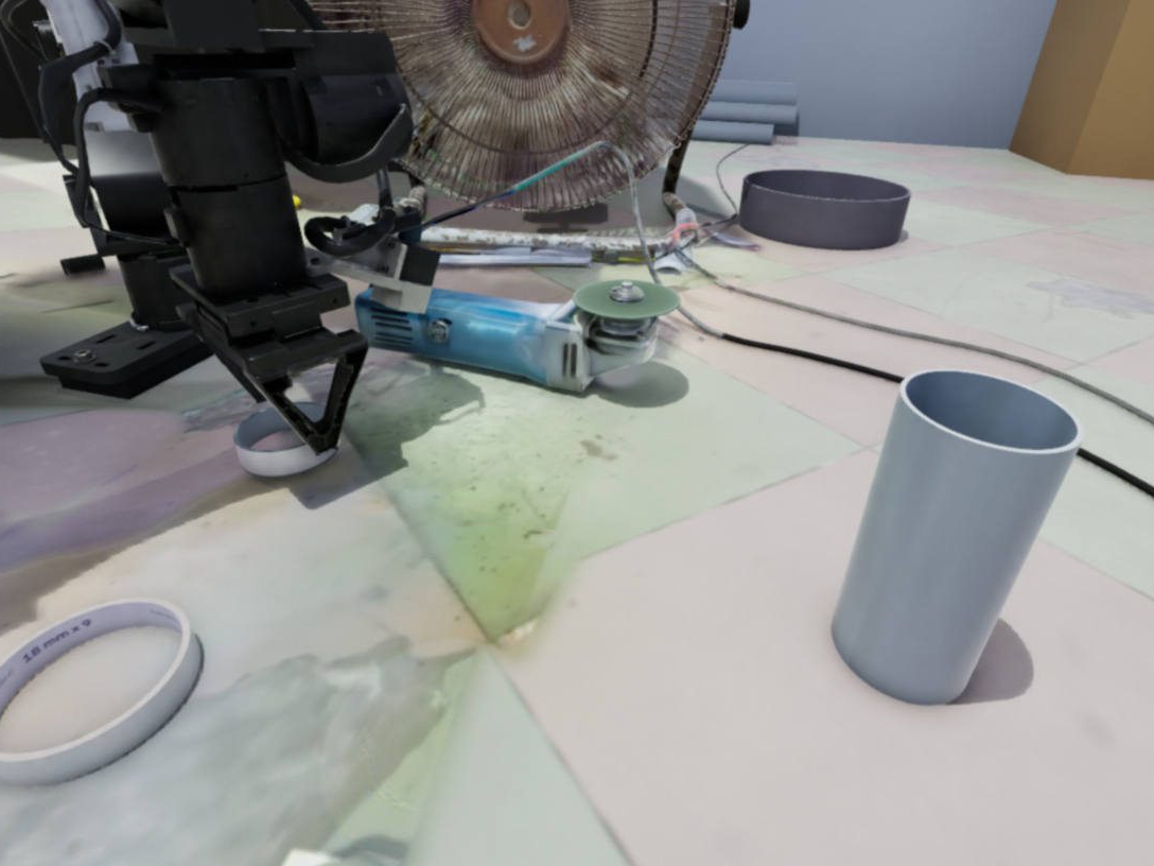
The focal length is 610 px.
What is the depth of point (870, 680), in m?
0.269
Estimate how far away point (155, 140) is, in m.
0.296
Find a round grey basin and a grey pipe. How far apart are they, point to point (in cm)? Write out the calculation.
Round grey basin: at (766, 212), depth ≈ 90.8 cm
Grey pipe: at (910, 573), depth ≈ 23.8 cm
Difference across the image ≈ 33.8 cm
Depth difference = 90.8 − 23.8 = 67.0 cm
Distance = √(difference across the image² + depth difference²) = √(33.8² + 67.0²) = 75.0 cm
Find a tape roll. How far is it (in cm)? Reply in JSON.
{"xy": [157, 710], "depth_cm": 24.1}
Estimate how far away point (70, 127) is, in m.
1.427
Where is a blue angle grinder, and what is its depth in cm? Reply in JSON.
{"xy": [531, 346], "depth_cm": 48.0}
